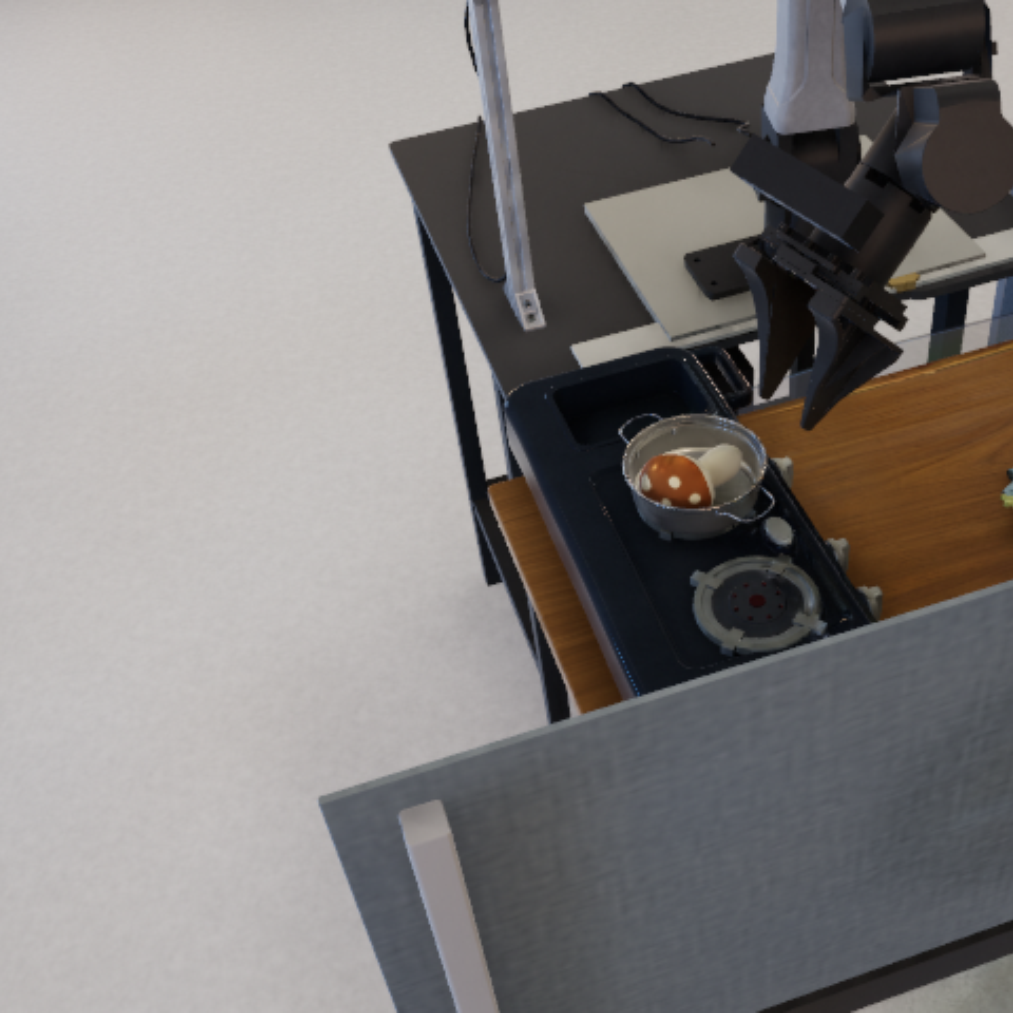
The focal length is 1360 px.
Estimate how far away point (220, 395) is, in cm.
228.0
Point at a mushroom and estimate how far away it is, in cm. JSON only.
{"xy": [695, 475], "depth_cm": 89.9}
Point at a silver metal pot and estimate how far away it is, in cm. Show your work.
Pixel: (739, 497)
Edge pixels: (627, 479), (767, 463)
Size in the image = √((767 - 627)² + (479 - 463)²) = 141 px
Physical size ≈ 9.8 cm
Depth = focal length × physical size / size in the image = 1360 × 9.8 / 141 = 94.5 cm
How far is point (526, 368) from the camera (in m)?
1.160
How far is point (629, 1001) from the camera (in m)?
0.768
